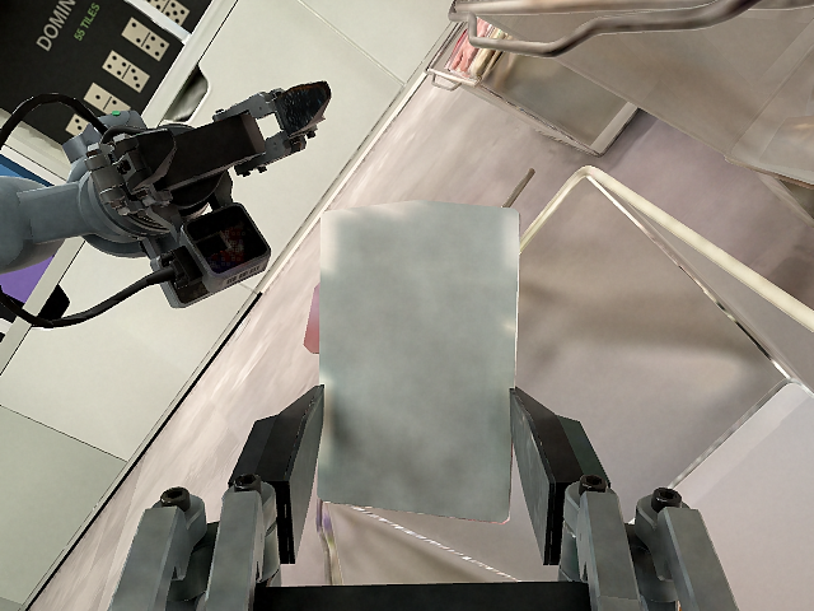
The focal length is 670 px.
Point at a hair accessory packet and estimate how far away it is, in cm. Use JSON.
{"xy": [383, 330], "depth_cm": 19.3}
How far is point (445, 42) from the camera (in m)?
0.83
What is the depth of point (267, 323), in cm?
148.7
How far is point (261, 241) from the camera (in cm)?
41.2
